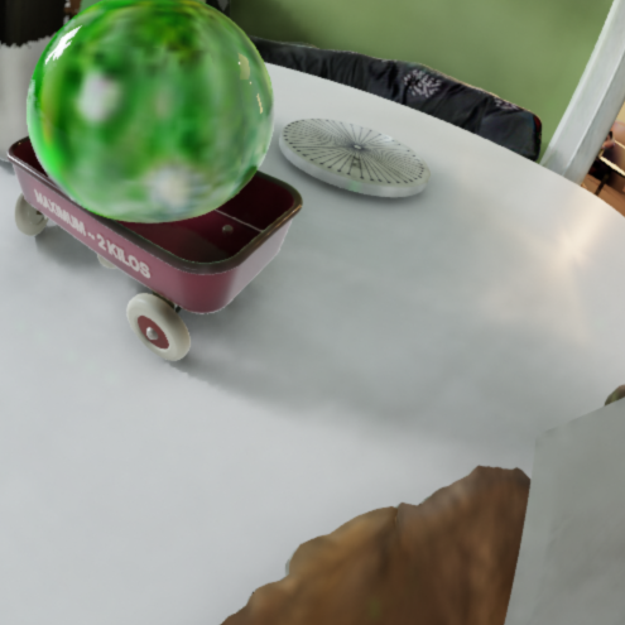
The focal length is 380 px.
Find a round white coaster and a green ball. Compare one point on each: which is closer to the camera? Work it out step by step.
Round white coaster: pixel (394, 174), depth ≈ 22.5 cm
Green ball: pixel (148, 75), depth ≈ 5.5 cm
Comparison: 5.5 < 22.5
Answer: green ball
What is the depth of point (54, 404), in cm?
7.7
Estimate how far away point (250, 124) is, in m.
0.075
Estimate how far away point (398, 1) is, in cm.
80.1
